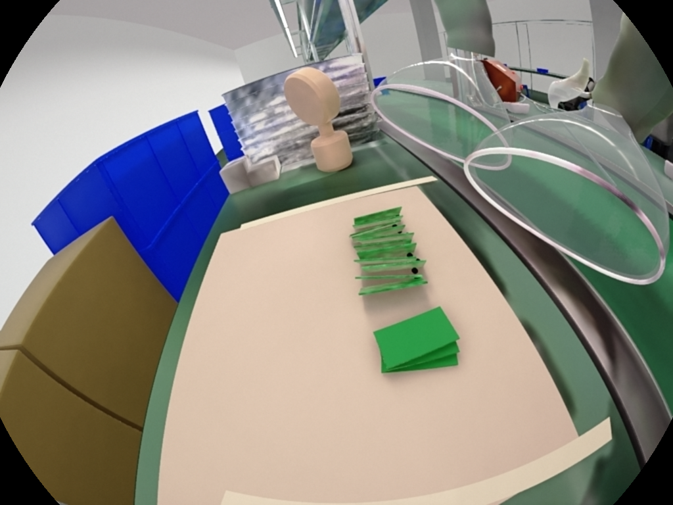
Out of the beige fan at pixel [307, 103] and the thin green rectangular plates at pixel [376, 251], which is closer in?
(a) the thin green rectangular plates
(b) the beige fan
(a) the thin green rectangular plates
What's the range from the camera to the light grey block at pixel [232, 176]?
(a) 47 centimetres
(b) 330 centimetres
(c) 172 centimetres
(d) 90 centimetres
(a) 47 centimetres
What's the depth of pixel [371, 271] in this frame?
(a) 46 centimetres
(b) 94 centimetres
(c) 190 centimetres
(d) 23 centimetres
(d) 23 centimetres
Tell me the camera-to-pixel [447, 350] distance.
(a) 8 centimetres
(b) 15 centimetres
(b) 15 centimetres
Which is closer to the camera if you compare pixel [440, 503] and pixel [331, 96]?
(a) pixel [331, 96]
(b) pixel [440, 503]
(b) pixel [440, 503]
